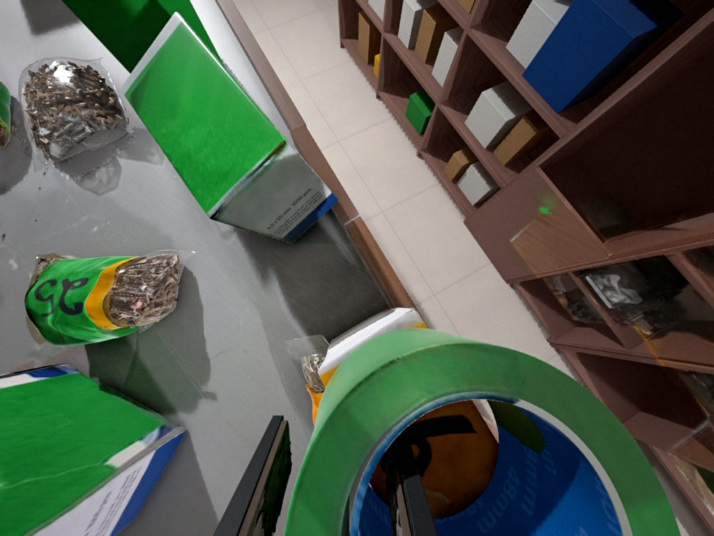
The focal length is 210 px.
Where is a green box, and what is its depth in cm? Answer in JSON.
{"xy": [250, 152], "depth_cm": 12.2}
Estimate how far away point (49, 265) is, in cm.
17.4
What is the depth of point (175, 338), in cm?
20.2
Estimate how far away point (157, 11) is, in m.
0.20
